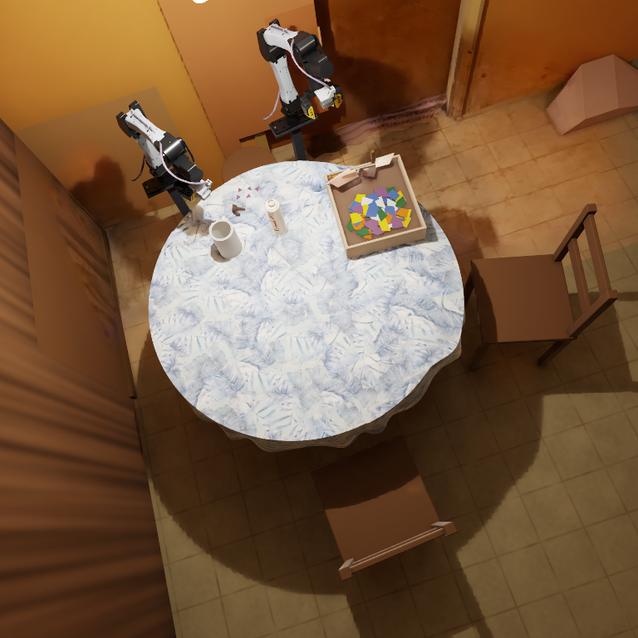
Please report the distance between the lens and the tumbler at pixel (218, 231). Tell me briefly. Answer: 7.0 ft, roughly.
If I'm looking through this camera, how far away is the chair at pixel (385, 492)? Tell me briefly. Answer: Around 6.8 ft.
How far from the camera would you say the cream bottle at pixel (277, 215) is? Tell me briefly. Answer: Depth: 6.8 ft.
